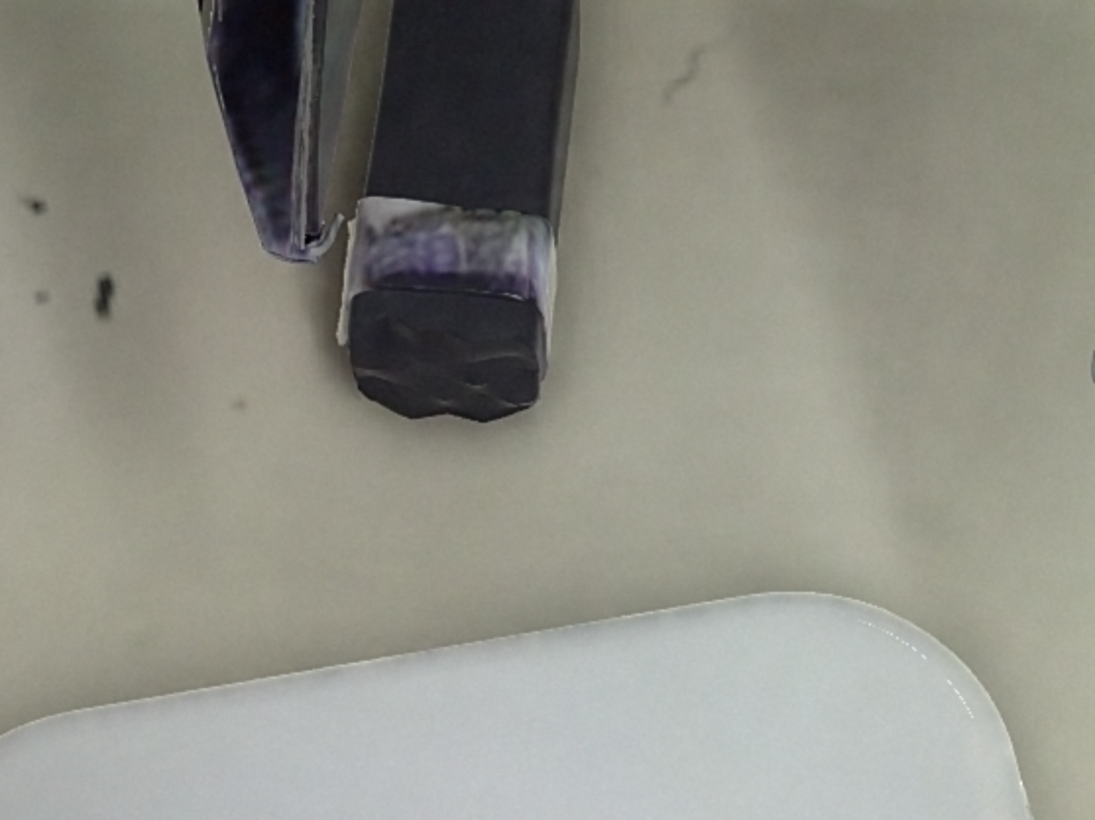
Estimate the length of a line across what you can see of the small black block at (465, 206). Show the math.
Actual size ≈ 1.7 cm
Edge pixels: (363, 196), (559, 216)
Apparent size = √((559 - 363)² + (216 - 196)²) = 197 px
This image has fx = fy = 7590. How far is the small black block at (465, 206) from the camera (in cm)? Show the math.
Distance = focal length · actual size / apparent size = 7590 · 1.7 / 197 = 65.5 cm
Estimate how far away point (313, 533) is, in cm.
62.3
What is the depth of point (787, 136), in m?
0.638
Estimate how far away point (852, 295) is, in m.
0.631
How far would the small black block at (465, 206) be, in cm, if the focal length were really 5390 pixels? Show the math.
Distance = focal length · actual size / apparent size = 5390 · 1.7 / 197 = 46.5 cm
